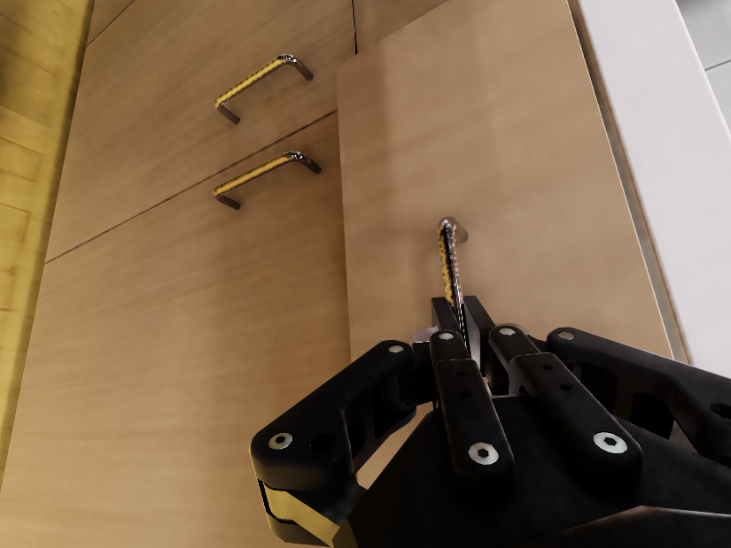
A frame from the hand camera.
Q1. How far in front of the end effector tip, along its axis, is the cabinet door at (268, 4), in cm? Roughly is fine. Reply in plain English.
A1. The along-axis distance from the fingertips to the cabinet door at (268, 4) works out to 35 cm.

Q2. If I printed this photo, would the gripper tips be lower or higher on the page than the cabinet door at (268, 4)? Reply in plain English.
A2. In the photo, the gripper tips appear lower than the cabinet door at (268, 4).

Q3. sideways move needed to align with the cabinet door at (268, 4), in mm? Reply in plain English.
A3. Lining my fingers up with the cabinet door at (268, 4) takes a sideways move of 158 mm to the left.

